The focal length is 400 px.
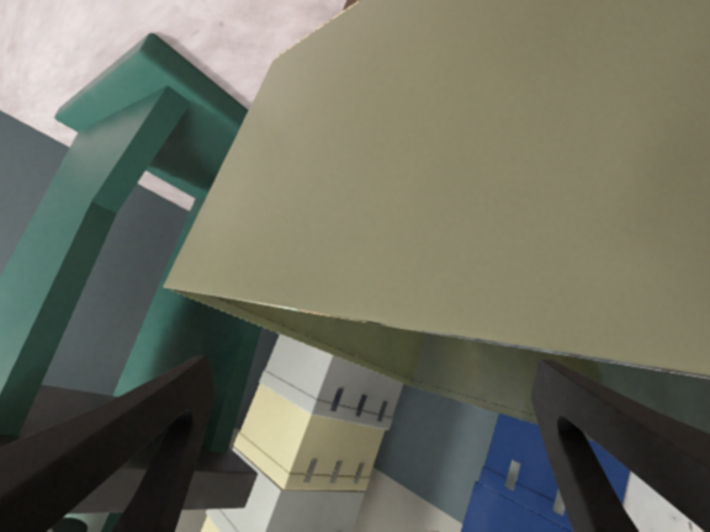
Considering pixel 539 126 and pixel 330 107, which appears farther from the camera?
pixel 330 107

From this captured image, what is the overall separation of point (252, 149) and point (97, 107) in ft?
2.75

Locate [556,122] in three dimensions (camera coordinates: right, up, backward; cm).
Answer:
(9.2, 6.6, -18.8)

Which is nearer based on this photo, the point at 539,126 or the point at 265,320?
the point at 539,126

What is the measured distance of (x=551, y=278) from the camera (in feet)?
0.52

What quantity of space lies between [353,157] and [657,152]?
18.1cm

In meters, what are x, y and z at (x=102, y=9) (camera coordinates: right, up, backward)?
(-0.435, 0.443, -0.680)

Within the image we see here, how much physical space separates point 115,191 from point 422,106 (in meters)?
0.75

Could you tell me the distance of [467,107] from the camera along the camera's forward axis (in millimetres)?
232

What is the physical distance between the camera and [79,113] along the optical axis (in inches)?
43.23

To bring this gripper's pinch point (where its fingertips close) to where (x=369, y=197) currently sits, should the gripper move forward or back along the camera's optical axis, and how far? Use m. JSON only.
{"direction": "forward", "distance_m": 0.144}

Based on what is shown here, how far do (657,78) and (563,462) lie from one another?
0.517 feet

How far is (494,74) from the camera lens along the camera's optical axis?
0.23 metres

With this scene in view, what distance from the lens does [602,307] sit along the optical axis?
142mm

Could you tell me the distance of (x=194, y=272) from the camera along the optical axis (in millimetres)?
382

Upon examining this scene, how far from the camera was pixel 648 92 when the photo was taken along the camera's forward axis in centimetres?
16.5

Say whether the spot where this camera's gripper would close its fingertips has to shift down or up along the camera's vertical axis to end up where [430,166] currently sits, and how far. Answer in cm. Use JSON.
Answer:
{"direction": "up", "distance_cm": 8.7}

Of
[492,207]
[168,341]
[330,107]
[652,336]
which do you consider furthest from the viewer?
[168,341]

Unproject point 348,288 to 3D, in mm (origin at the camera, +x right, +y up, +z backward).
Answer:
(-4, -13, -233)

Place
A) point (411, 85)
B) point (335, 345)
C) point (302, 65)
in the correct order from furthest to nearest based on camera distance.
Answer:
point (335, 345) > point (302, 65) > point (411, 85)

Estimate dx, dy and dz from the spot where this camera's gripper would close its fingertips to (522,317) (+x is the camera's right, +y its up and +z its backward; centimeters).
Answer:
(6.1, 1.0, -4.7)

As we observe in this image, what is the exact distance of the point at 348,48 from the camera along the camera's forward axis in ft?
1.23

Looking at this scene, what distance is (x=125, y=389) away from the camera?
4.301 ft

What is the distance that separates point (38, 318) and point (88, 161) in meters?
0.44

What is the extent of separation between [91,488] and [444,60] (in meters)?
0.28

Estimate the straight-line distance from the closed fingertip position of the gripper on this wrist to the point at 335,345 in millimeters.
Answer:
504
